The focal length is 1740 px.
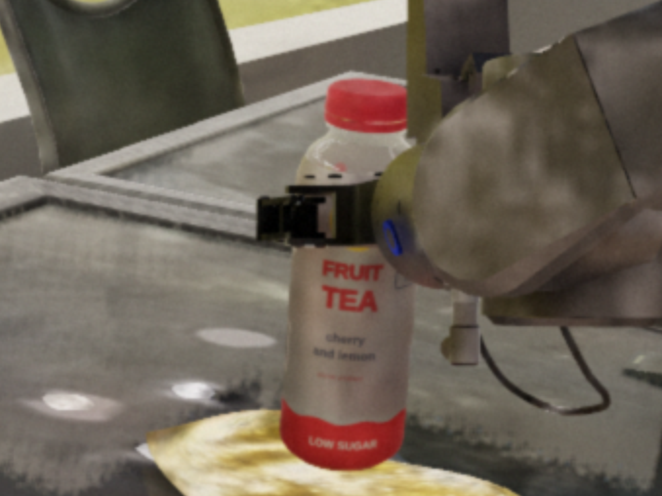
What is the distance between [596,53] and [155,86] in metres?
1.588

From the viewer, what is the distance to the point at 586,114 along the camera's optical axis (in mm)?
473

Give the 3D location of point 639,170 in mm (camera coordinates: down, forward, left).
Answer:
(-21, 463, -83)

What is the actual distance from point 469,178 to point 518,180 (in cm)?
1.9

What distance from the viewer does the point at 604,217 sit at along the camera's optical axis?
468 mm

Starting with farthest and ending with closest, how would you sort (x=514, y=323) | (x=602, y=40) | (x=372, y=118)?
1. (x=372, y=118)
2. (x=514, y=323)
3. (x=602, y=40)

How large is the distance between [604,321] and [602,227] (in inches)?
2.04

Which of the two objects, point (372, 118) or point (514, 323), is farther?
point (372, 118)

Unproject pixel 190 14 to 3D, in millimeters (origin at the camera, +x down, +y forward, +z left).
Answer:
(-284, 2118, 171)

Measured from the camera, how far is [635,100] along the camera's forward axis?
0.468 metres

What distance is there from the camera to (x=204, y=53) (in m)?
2.126

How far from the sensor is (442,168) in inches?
19.99

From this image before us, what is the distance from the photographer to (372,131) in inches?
30.14

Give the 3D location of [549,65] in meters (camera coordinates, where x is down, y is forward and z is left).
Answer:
(-0.051, 0.483, -0.061)

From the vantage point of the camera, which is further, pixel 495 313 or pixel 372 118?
pixel 372 118

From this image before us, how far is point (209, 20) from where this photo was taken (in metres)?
2.155

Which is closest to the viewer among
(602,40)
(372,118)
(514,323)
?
(602,40)

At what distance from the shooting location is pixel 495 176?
49.2cm

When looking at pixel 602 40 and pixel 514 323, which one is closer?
pixel 602 40

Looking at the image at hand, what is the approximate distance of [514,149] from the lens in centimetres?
48.6

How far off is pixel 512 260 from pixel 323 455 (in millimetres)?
336

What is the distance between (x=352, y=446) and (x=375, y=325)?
60mm

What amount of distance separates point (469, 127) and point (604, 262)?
56mm
